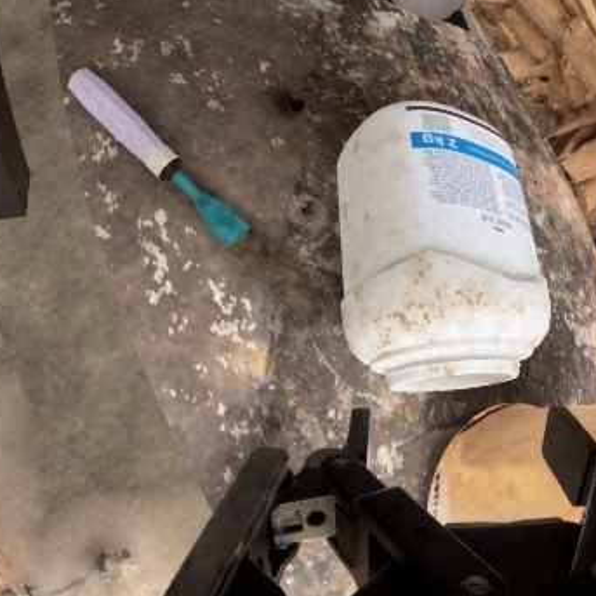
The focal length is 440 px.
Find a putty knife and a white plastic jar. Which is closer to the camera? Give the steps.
Putty knife: pixel (263, 254), depth ≈ 28.1 cm
White plastic jar: pixel (430, 324), depth ≈ 22.1 cm
Compare the depths: 22.1 < 28.1
Closer: white plastic jar
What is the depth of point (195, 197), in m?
0.262
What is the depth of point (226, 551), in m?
0.079
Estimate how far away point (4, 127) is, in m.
0.518
